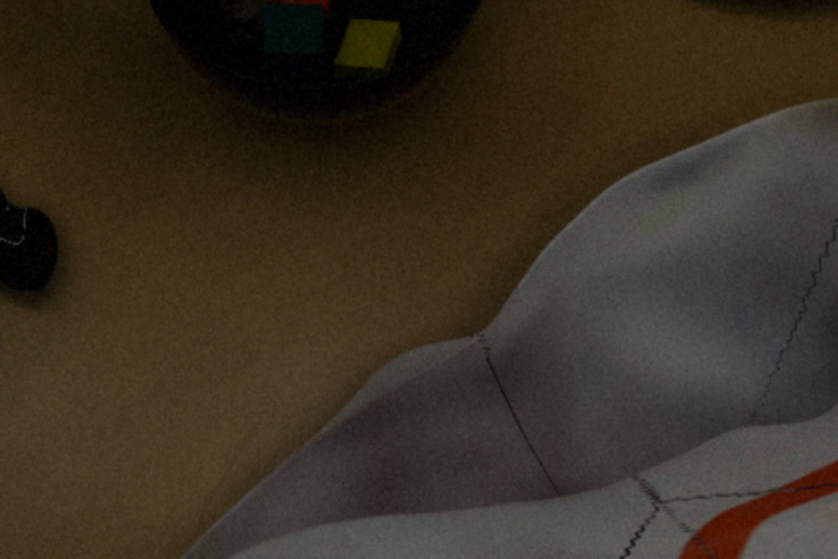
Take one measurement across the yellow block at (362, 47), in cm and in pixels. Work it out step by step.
True size ≈ 2.8 cm
Edge pixels: (343, 41), (395, 58)
Size in pixels = √((395 − 343)² + (58 − 41)²) = 55 px
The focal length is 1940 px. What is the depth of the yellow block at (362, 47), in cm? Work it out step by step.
Depth = focal length × true size ÷ size in pixels = 1940 × 2.8 ÷ 55 = 98.8 cm
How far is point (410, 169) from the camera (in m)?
0.952
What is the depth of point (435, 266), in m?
0.916
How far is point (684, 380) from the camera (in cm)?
83.9
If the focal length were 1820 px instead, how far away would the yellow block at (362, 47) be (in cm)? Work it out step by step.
Depth = focal length × true size ÷ size in pixels = 1820 × 2.8 ÷ 55 = 92.7 cm
